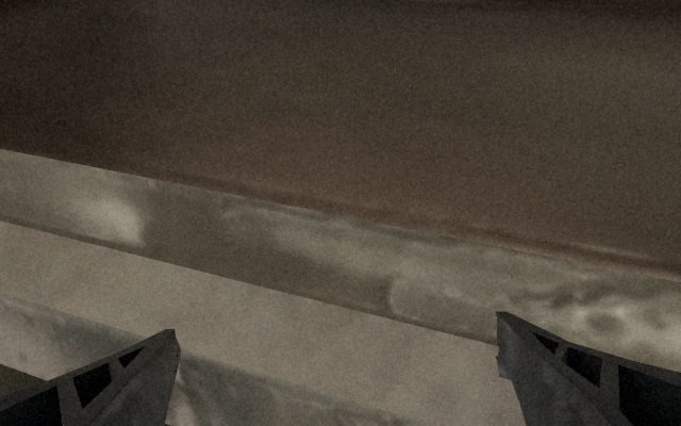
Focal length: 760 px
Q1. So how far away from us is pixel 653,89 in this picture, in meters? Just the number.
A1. 0.247

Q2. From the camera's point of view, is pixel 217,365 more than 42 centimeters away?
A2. no

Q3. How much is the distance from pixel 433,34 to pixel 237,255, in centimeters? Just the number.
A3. 15.8

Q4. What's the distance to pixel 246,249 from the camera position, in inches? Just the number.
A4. 8.0

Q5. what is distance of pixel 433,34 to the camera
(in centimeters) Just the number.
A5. 31.9

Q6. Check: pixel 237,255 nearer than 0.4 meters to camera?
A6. yes

